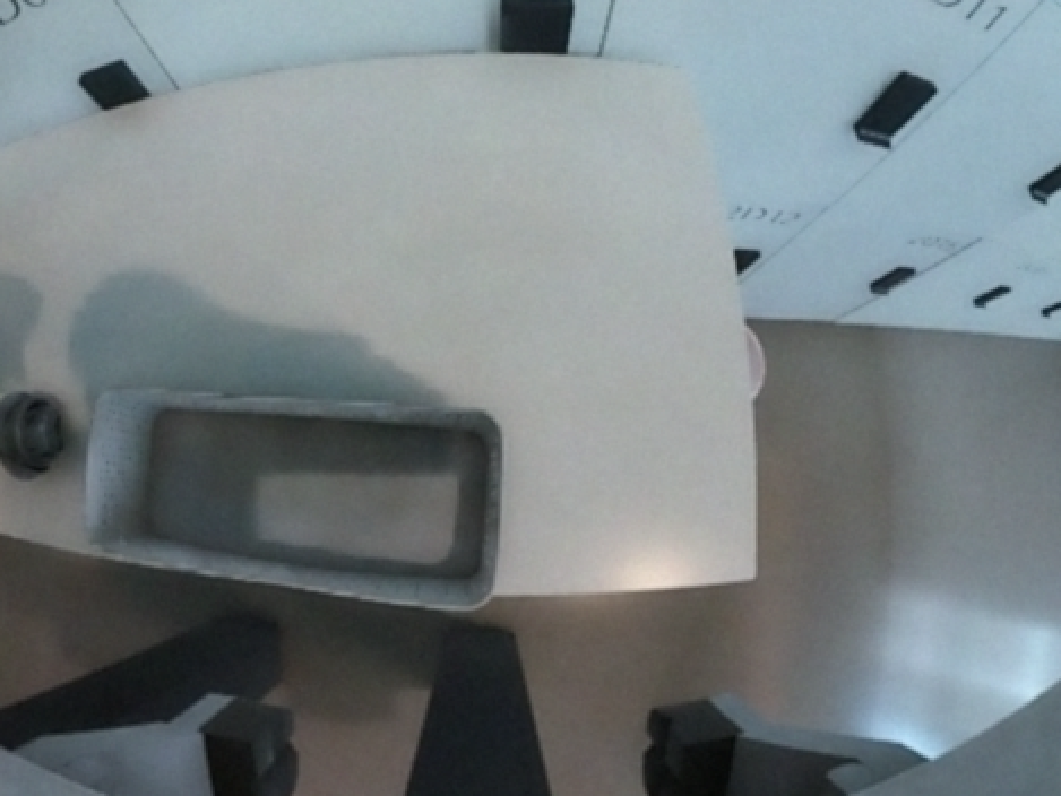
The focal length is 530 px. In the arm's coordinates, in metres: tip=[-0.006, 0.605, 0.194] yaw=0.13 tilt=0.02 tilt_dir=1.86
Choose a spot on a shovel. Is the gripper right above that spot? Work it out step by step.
Shovel: at (28, 428)
Going straight down, the gripper lands at: (477, 562)
Offset right in the image ≈ -0.313 m
Offset up in the image ≈ 0.072 m
Image right, in the arm's axes = (cos(yaw), sin(yaw)) = (cos(0.13), sin(0.13)) = (0.992, 0.130)
Image up, in the arm's axes = (-sin(yaw), cos(yaw)) = (-0.130, 0.992)
Move = offset right × image right + offset up × image up = -0.313 × (0.992, 0.130) + 0.072 × (-0.130, 0.992) = (-0.320, 0.031) m
Goal = tip + move = (-0.006, 0.605) + (-0.320, 0.031) = (-0.326, 0.636) m
Length of the move = √((-0.320)² + 0.031²) = 0.321 m
Lined up (within 0.02 m)? 0.321 ≥ 0.02, so no
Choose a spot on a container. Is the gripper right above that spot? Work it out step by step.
Container: at (349, 514)
Going straight down, the gripper lands at: (477, 562)
Offset right in the image ≈ -0.076 m
Offset up in the image ≈ 0.028 m
Image right, in the arm's axes = (cos(yaw), sin(yaw)) = (cos(0.13), sin(0.13)) = (0.992, 0.130)
Image up, in the arm's axes = (-sin(yaw), cos(yaw)) = (-0.130, 0.992)
Move = offset right × image right + offset up × image up = -0.076 × (0.992, 0.130) + 0.028 × (-0.130, 0.992) = (-0.079, 0.018) m
Goal = tip + move = (-0.006, 0.605) + (-0.079, 0.018) = (-0.085, 0.623) m
Length of the move = √((-0.079)² + 0.018²) = 0.081 m
Lined up (within 0.02 m)? 0.081 ≥ 0.02, so no
